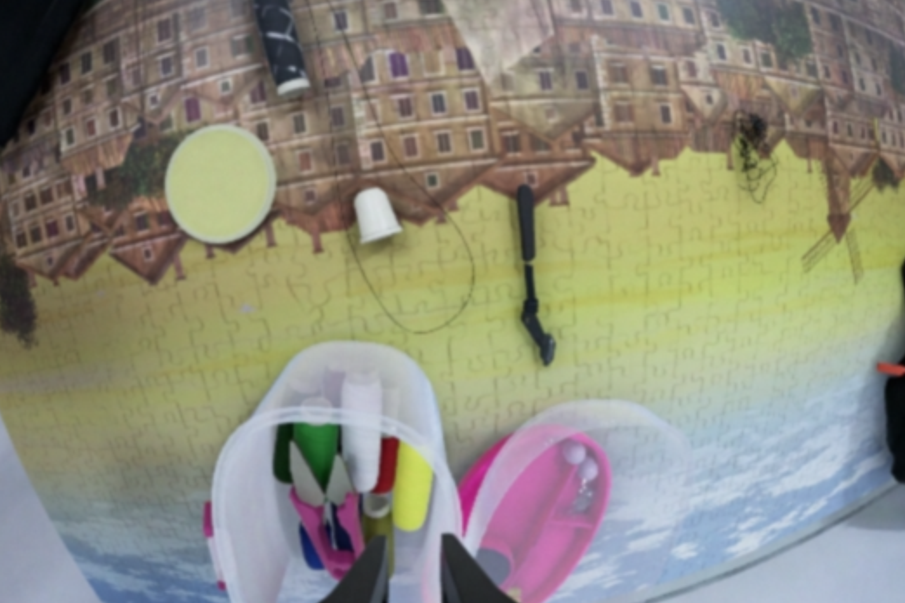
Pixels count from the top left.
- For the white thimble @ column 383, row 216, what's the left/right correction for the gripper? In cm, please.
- 1.1cm left to line up with the white thimble @ column 383, row 216.
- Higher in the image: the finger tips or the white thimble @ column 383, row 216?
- The white thimble @ column 383, row 216 is higher in the image.
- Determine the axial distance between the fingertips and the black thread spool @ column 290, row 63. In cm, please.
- About 7.1cm, forward only.
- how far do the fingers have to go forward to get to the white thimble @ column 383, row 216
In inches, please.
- The white thimble @ column 383, row 216: 2.9in.
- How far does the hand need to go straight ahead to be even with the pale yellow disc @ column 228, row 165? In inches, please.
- Estimated 3.2in.
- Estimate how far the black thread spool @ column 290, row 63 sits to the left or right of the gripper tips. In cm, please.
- 4.3cm left, more or less.
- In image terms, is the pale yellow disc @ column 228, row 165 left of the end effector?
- Yes
